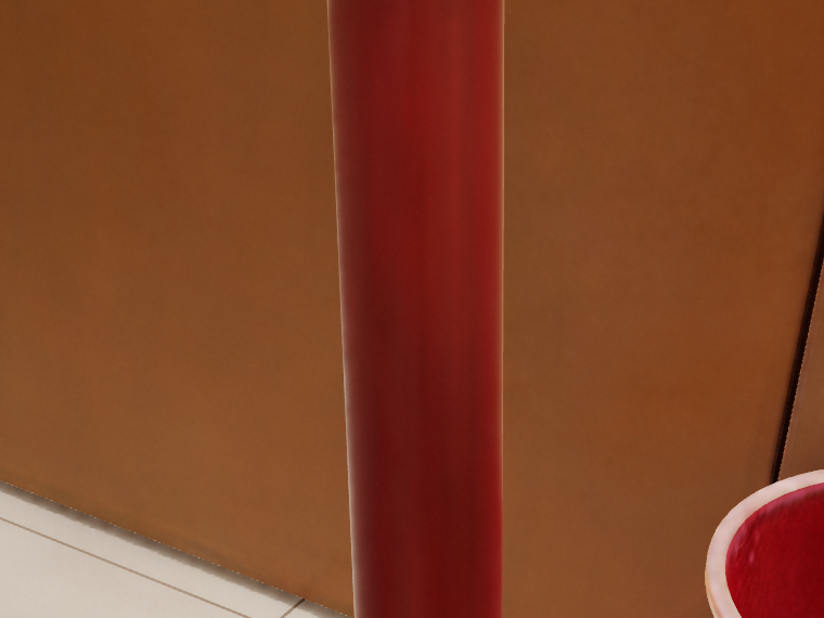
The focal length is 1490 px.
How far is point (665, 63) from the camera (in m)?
0.844
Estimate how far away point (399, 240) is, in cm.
15.8
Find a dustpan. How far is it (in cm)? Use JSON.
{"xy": [427, 188], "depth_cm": 15.6}
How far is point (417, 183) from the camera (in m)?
0.155
